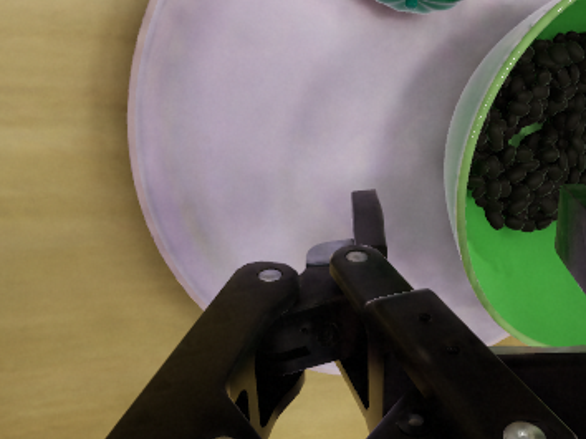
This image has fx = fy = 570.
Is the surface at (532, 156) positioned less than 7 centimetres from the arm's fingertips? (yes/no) No.
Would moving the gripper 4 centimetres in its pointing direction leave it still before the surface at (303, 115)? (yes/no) Yes.
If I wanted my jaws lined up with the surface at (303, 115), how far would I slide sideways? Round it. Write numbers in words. Left: five centimetres.
